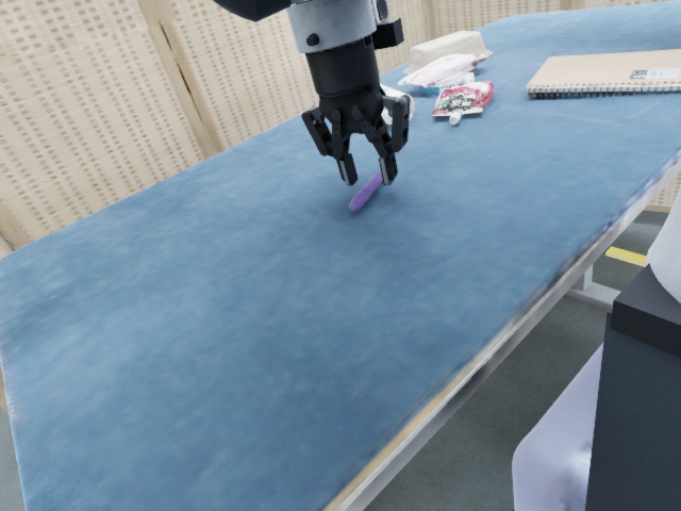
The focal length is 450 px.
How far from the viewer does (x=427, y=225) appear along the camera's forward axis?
1.629 ft

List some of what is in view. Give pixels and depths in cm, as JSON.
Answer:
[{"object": "brown spiral notebook", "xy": [550, 80], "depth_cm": 72.5}]

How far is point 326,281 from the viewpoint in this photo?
45.6 centimetres

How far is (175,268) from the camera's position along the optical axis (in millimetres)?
555

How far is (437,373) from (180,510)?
0.196 m

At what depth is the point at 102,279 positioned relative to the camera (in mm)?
579

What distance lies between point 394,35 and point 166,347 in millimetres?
416

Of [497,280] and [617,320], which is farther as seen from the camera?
[497,280]

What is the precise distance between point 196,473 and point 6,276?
1.773 feet

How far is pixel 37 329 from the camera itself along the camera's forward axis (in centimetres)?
51.6

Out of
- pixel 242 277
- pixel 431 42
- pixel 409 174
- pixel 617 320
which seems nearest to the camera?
pixel 617 320

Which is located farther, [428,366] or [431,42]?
[431,42]

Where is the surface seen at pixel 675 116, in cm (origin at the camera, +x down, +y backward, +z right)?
(-17.4, -56.3, 42.0)

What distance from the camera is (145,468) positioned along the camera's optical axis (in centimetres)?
32.2

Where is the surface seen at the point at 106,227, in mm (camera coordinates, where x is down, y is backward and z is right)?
(-46, -724, -377)

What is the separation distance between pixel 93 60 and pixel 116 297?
60.1 centimetres

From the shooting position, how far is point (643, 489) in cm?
40.9

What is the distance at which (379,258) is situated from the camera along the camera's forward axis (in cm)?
46.7
